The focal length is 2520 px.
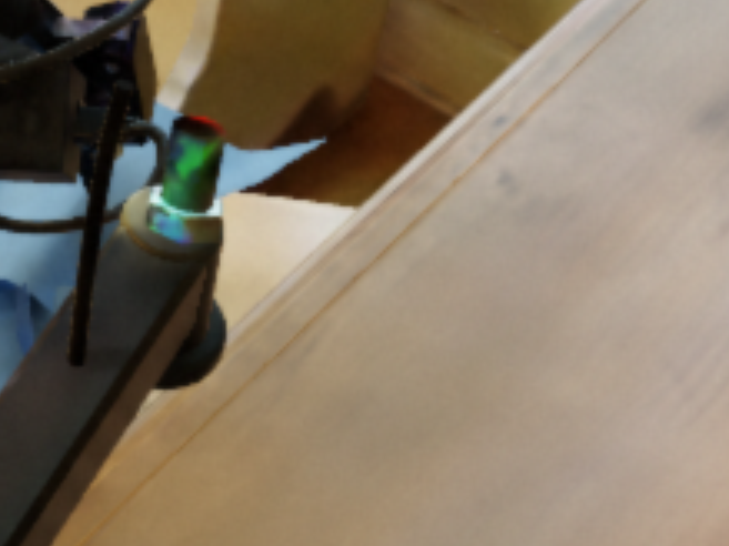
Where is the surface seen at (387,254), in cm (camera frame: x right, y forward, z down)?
(0.8, 90.7, -0.7)

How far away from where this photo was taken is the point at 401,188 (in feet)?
3.071

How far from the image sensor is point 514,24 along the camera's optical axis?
201.8 centimetres

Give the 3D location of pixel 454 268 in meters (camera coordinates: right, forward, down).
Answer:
(0.032, 0.907, -0.002)

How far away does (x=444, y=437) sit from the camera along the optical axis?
85.3cm

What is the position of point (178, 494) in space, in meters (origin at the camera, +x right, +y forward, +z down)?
(-0.060, 0.819, 0.072)

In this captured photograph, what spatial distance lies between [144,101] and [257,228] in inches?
17.29

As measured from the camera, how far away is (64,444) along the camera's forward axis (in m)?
0.510

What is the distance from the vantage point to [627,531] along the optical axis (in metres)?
0.838

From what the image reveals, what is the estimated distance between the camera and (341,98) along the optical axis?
6.740 feet

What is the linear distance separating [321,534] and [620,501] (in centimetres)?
10.3

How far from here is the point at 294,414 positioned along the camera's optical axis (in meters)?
0.850

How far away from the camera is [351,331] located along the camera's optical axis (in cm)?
87.9

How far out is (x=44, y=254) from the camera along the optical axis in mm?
1136
